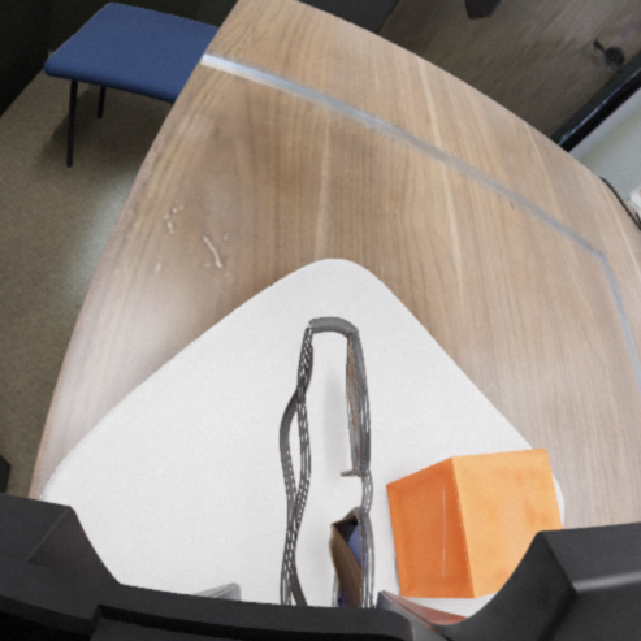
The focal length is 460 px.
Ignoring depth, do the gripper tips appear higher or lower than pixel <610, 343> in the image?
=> lower
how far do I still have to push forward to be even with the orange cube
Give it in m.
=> 0.012
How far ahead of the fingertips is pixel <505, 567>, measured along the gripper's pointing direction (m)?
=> 0.009
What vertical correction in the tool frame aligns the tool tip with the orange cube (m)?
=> up: 0.013
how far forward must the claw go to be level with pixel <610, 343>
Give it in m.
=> 0.261
